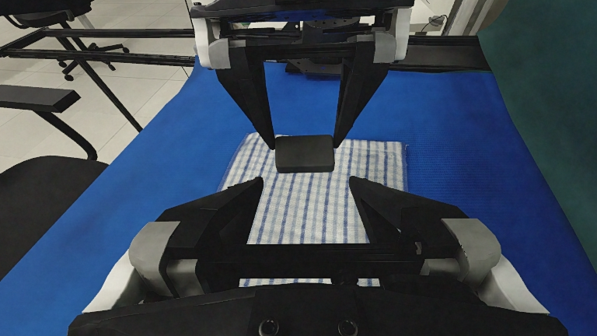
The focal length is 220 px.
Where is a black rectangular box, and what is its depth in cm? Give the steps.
Position in the image: (307, 148)
Edges: (275, 154), (334, 153)
Size in the image = √((334 − 275)² + (154 − 153)²) = 59 px
Real size ≈ 5.3 cm
Depth = focal length × real size / size in the image = 220 × 5.3 / 59 = 19.8 cm
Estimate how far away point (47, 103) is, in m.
0.56
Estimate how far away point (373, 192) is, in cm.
12.2
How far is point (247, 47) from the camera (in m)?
0.15
